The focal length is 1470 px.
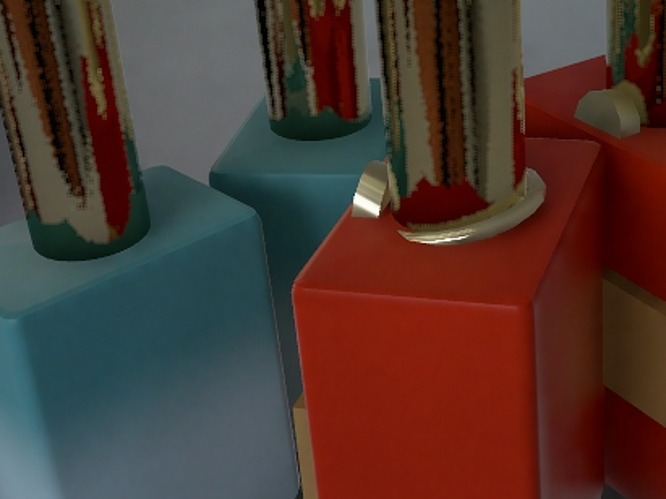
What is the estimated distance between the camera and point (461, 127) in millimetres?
131

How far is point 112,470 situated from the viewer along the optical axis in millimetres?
155

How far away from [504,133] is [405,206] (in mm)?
12

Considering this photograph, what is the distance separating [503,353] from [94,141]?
0.047m

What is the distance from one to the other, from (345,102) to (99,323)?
4.3 centimetres

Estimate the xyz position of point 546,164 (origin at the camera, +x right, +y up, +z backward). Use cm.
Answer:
(2.2, 0.9, -14.9)

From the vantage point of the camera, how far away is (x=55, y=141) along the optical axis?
0.474ft

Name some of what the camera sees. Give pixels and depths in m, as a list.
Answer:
- turquoise polish bottle [111, 472]: 0.155 m

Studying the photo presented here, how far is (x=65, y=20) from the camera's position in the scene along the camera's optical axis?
0.139m

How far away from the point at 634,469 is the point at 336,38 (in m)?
0.060

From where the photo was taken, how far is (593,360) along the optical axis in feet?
0.512

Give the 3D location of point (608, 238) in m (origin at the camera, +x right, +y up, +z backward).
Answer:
(0.030, 0.001, -0.157)

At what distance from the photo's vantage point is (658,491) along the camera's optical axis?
0.536 feet

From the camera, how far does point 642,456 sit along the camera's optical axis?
164 millimetres

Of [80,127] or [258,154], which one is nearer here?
[80,127]

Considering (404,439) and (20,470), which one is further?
(20,470)

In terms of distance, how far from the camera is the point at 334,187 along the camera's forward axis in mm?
166
